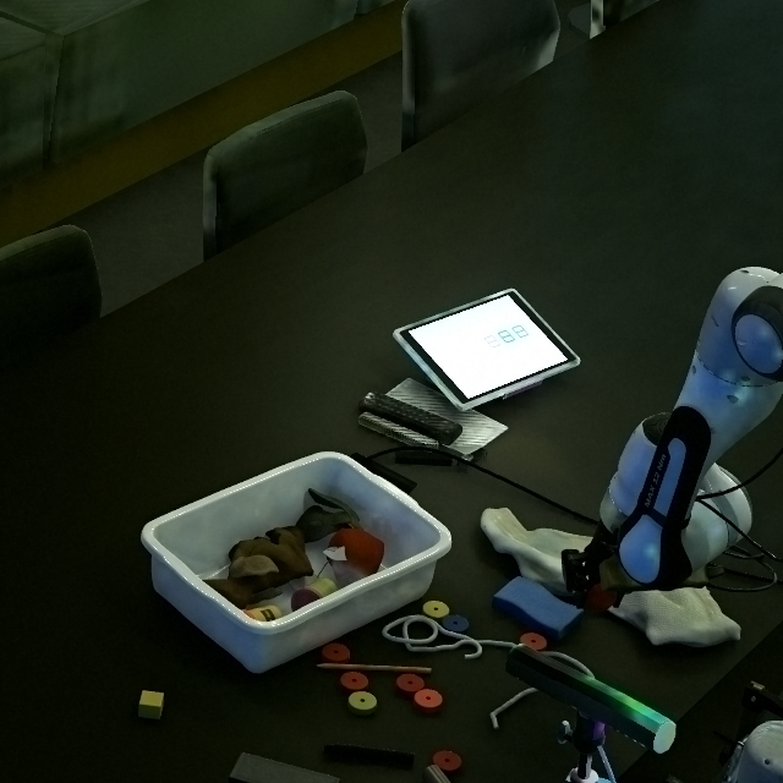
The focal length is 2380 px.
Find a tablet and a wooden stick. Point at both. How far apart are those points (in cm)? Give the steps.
Tablet: pixel (480, 357), depth ~ 370.0 cm
Wooden stick: pixel (357, 667), depth ~ 311.5 cm
Difference across the image ~ 45.2 cm
Depth difference = 370.0 - 311.5 = 58.5 cm
Total distance = sqrt(difference across the image**2 + depth difference**2) = sqrt(45.2**2 + 58.5**2) = 73.9 cm
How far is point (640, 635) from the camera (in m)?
3.247
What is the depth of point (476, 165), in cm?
439.8
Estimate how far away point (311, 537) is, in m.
3.319
